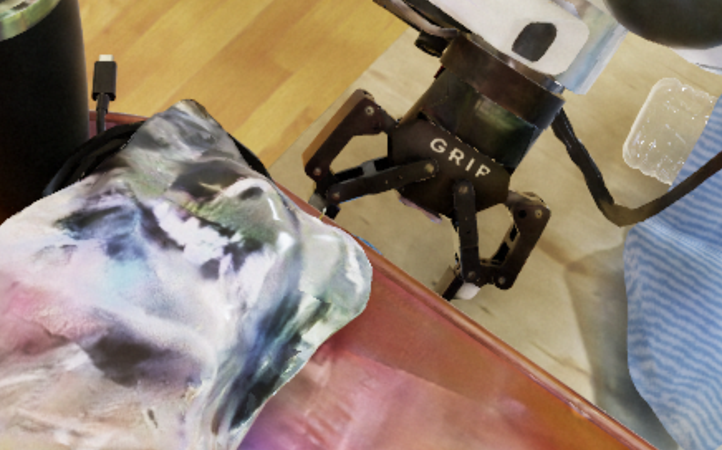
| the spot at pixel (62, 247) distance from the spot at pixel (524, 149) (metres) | 0.305 |
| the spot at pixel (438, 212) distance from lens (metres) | 0.856 |
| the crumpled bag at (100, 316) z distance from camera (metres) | 0.642 |
